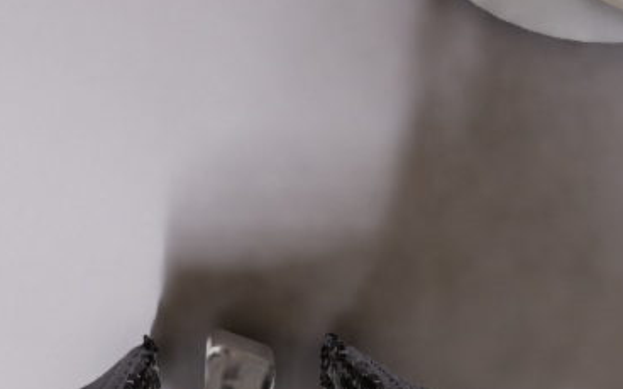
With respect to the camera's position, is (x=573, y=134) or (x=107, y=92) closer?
(x=107, y=92)

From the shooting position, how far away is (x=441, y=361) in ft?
0.537

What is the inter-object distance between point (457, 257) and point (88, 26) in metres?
0.102

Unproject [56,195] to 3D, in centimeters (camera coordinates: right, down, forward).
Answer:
(-6.0, 0.0, 13.2)

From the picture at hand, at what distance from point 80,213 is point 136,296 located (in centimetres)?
2.6

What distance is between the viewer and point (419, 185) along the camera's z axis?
0.146 metres

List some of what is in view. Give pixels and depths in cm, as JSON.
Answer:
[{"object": "small grey block", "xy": [231, 356], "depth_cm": 14.3}]

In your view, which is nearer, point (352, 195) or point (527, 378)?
point (352, 195)

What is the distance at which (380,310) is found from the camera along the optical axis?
156mm

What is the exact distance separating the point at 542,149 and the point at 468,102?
0.022 m

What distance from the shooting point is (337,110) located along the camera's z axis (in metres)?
0.137

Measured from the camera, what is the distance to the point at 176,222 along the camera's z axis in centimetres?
13.9

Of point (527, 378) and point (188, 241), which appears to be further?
point (527, 378)

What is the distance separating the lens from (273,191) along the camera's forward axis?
141mm

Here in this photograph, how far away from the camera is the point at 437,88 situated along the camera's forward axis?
0.139m

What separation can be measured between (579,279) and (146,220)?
0.109 metres

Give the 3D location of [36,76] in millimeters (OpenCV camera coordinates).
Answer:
(-60, -26, 123)

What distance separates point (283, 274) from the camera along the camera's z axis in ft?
0.486
